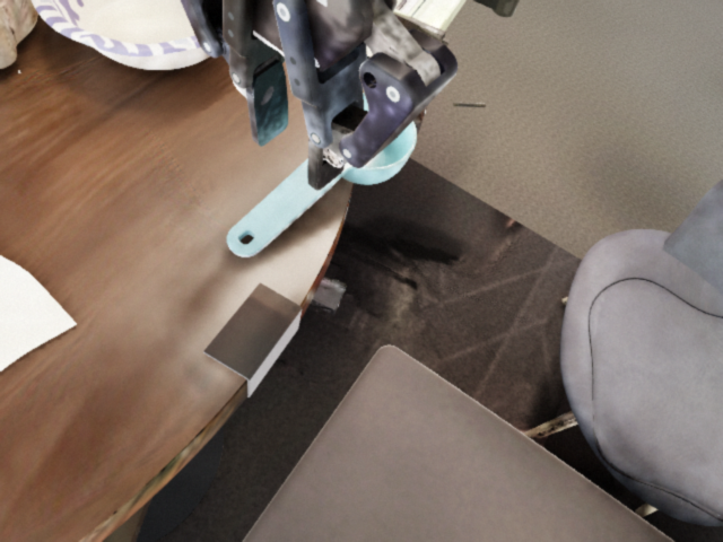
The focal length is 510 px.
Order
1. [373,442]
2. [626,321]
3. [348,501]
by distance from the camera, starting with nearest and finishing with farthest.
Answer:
[348,501] → [373,442] → [626,321]

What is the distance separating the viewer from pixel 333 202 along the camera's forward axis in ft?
1.068

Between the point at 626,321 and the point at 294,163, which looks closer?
the point at 294,163

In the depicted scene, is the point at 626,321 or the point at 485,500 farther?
the point at 626,321

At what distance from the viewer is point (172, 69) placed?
0.364 metres

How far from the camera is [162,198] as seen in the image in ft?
0.995

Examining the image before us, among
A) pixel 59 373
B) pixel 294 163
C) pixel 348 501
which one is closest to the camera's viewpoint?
pixel 59 373

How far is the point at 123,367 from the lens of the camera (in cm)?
24.7

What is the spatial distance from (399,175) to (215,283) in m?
1.631

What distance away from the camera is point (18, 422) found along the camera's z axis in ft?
0.740

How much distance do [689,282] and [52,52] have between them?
4.181 feet

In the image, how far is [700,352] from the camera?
3.558 feet

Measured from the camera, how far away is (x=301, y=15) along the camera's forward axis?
0.565ft

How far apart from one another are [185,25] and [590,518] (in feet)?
3.423

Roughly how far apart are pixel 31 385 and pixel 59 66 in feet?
0.748

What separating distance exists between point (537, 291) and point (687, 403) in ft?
2.235

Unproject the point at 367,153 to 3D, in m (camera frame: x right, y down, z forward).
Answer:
(0.002, -0.047, 0.202)

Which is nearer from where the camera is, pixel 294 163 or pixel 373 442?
pixel 294 163

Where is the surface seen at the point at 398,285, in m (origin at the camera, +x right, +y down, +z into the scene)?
(0.115, 0.044, 1.596)

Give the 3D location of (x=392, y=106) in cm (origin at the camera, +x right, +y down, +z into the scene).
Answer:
(1.1, -5.6, 17.3)

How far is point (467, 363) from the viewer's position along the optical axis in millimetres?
1491

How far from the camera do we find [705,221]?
121.0 centimetres

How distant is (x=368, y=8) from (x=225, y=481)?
1.240 m
